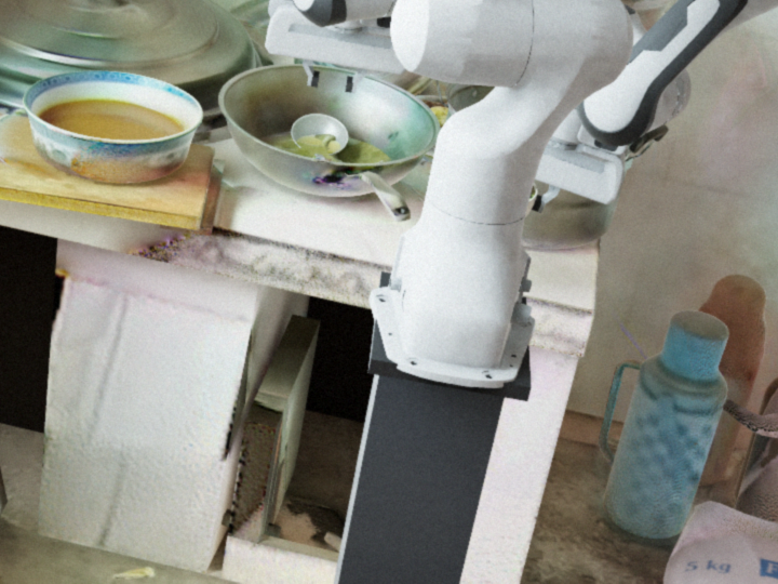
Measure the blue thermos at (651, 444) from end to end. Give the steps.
Real size ≈ 42.0 cm
Endpoints: (625, 530), (693, 310)
Size in pixels = √((693 - 625)² + (530 - 310)²) = 230 px
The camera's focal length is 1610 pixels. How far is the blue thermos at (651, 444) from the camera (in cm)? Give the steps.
Depth = focal length · real size / size in pixels = 1610 · 42.0 / 230 = 294.0 cm
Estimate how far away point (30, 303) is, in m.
2.746
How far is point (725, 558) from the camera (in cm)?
262.6
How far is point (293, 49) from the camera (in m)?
2.201
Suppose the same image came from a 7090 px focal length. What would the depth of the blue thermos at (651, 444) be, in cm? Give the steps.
Depth = focal length · real size / size in pixels = 7090 · 42.0 / 230 = 1294.7 cm
